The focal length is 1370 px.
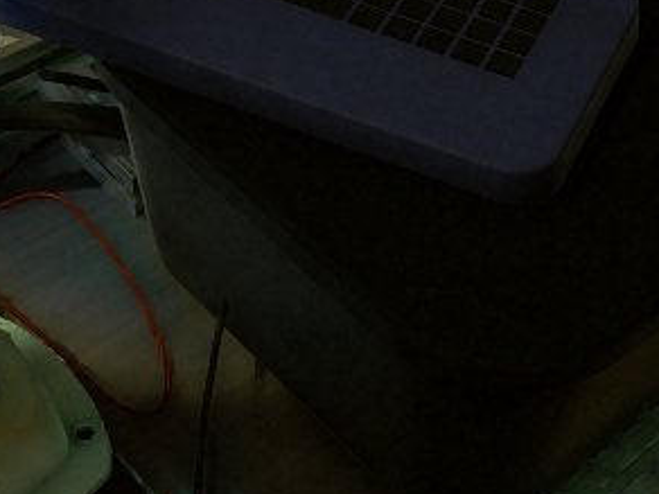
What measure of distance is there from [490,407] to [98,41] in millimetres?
270

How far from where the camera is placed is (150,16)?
699mm

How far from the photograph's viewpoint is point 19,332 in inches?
29.85

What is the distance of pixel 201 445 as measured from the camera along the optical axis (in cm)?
73.1

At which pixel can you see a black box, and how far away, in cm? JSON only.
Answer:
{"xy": [522, 350], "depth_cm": 59.8}

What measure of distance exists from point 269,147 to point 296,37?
0.062 meters

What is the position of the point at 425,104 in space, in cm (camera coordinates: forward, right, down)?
(66.3, 4.7, -6.9)

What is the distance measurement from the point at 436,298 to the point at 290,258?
0.260ft

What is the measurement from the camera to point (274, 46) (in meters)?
0.688

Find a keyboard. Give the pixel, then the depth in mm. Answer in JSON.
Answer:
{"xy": [258, 19], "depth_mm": 701}

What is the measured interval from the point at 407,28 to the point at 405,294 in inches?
6.19

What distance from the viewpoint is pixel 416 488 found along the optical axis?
72.5cm

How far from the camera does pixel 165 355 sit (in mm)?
817

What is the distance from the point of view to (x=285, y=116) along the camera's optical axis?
677mm

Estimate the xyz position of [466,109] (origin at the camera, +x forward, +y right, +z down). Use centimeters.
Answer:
(66.2, 6.7, -6.7)

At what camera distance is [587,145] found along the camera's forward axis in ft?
2.242
